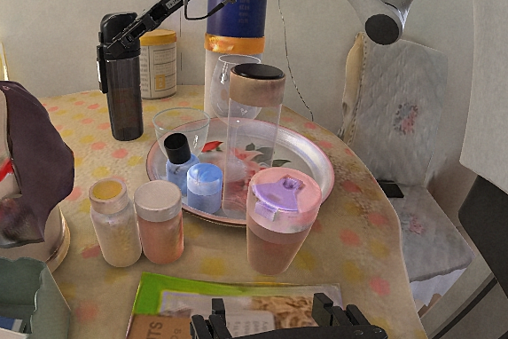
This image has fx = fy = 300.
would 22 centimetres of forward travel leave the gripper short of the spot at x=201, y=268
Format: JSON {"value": false}
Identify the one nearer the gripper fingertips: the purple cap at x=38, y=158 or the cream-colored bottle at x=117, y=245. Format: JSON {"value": "cream-colored bottle"}
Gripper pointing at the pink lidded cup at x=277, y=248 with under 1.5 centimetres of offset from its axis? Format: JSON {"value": false}
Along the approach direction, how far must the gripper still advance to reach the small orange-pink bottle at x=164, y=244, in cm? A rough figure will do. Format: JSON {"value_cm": 15}
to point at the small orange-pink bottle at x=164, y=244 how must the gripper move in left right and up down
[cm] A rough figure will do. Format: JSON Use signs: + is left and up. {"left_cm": 9, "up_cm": 1}
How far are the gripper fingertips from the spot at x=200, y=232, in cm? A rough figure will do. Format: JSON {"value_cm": 22}
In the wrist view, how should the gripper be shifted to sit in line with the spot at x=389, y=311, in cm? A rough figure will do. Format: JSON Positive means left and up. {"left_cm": -18, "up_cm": -7}
